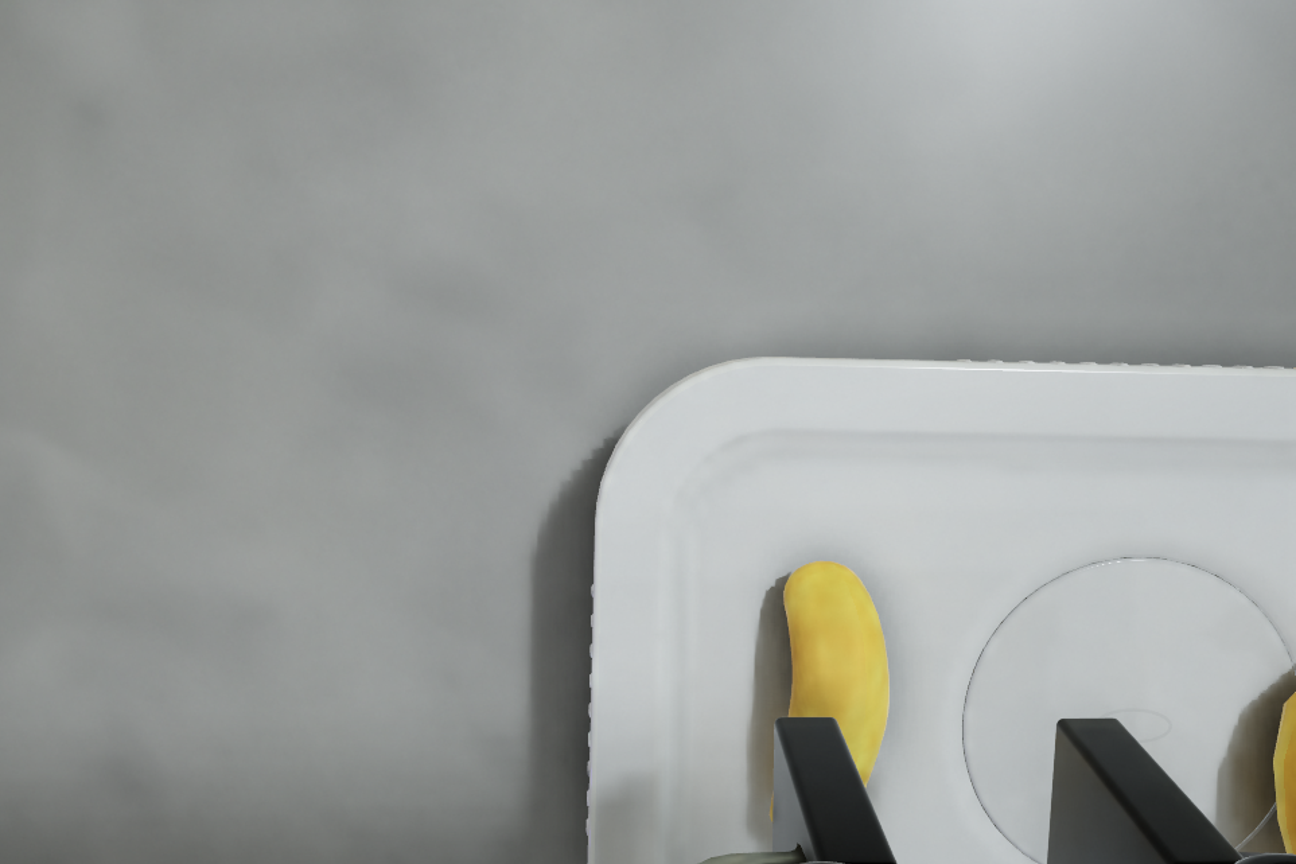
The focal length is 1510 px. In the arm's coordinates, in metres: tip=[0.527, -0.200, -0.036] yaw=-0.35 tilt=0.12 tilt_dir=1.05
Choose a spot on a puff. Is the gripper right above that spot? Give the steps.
Puff: at (817, 618)
Spot straight below the gripper: (883, 713)
Gap right in the picture: about -0.010 m
Gap up in the picture: about 0.013 m
Picture right, in the arm's axes = (cos(yaw), sin(yaw)) = (cos(-0.35), sin(-0.35)) = (0.939, -0.343)
Picture up, in the arm's axes = (-sin(yaw), cos(yaw)) = (0.343, 0.939)
Move = gap right * picture right + gap up * picture up = -0.010 * (0.939, -0.343) + 0.013 * (0.343, 0.939) = (-0.005, 0.016) m
Target = tip + move = (0.527, -0.200) + (-0.005, 0.016) = (0.522, -0.184) m
Length of the move = sqrt((-0.005)^2 + 0.016^2) = 0.017 m
Lined up (within 0.02 m)? 0.017 < 0.02, so yes
